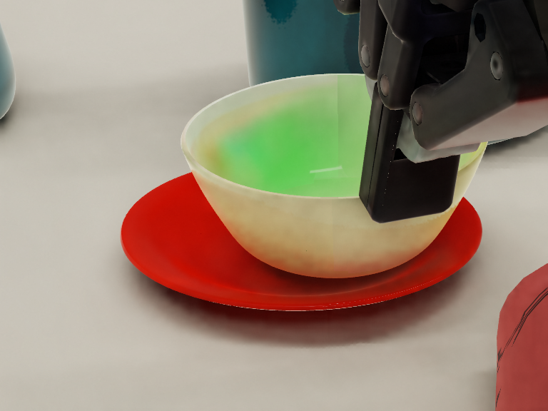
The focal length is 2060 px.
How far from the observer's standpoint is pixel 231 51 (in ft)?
2.41

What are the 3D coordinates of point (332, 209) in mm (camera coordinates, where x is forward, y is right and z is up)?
(516, 15, -1)

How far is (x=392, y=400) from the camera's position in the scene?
1.637 feet

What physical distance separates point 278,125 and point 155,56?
15.7 cm

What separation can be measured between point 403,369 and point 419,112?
0.08 metres

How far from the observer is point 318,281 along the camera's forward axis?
55.2cm

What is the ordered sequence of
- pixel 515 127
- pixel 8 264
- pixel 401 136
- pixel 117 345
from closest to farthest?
pixel 515 127 < pixel 401 136 < pixel 117 345 < pixel 8 264

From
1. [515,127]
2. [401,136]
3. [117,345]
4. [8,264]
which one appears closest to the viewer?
[515,127]

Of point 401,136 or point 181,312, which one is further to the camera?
point 181,312

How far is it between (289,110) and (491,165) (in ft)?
0.26

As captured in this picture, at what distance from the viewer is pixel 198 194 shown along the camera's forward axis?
0.59 metres

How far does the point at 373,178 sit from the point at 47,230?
133mm

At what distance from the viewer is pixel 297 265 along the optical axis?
0.54 m

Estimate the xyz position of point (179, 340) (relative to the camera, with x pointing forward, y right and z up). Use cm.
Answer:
(53.1, -2.4, -3.5)

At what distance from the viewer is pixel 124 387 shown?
1.669 feet

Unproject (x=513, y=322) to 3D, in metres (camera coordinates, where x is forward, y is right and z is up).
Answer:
(0.484, 0.056, -0.027)

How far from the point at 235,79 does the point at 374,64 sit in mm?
231

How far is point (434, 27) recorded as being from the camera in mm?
457

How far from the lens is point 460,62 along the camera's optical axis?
1.547 feet

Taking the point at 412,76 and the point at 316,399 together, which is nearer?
the point at 412,76

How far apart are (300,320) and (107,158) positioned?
0.426 ft

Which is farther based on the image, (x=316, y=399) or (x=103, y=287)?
(x=103, y=287)

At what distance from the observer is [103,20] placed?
0.77 metres
